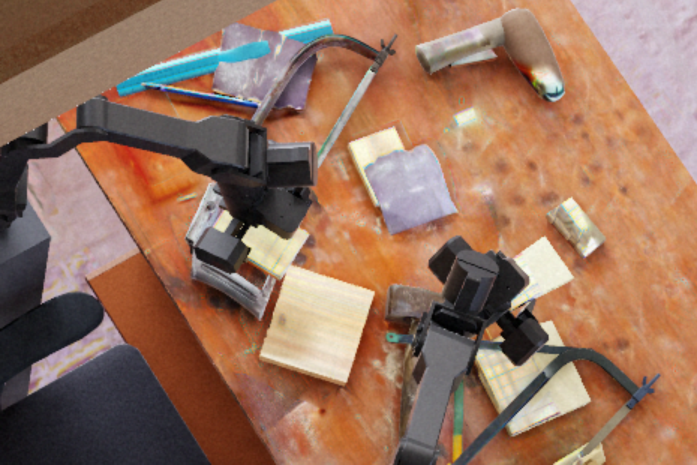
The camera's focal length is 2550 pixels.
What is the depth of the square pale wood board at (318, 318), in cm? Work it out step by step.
Real size: about 13.8 cm
Edge pixels: (301, 373), (331, 277)
Size in the image = sqrt((331 - 301)^2 + (373 - 277)^2) = 101 px
Depth = focal length * real size / size in the image = 2550 * 13.8 / 101 = 348.4 cm
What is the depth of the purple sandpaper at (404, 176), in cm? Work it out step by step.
Real size: about 10.7 cm
Edge pixels: (395, 151), (422, 223)
Size in the image = sqrt((422 - 395)^2 + (223 - 151)^2) = 77 px
Depth = focal length * real size / size in the image = 2550 * 10.7 / 77 = 354.4 cm
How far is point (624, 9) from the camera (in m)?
4.65
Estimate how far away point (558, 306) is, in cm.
352.4
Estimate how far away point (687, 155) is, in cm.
457.8
